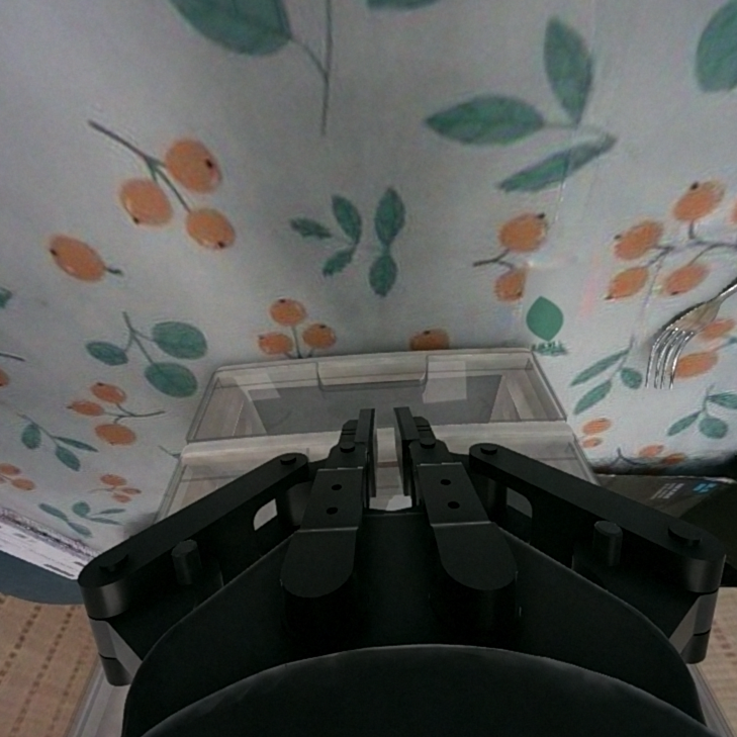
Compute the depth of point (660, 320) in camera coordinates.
0.218 m
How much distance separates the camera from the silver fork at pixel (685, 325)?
0.216 m
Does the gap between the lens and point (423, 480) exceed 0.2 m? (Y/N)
N
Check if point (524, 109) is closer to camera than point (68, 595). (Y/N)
Y
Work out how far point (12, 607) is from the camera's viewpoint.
0.669 m
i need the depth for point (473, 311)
0.211 m
